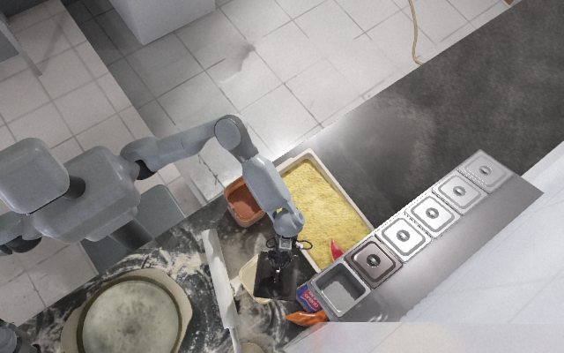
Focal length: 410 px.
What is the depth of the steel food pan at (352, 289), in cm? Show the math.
Actual span ≈ 17.2 cm
Opposite edges: (326, 269), (355, 305)
Span in the image = √((355 - 326)² + (305 - 269)²) = 46 px
Distance from the camera = focal length · actual span / span in the image = 410 · 17.2 / 46 = 153.3 cm
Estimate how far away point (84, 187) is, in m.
1.270
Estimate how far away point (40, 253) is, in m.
2.508
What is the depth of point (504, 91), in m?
2.279
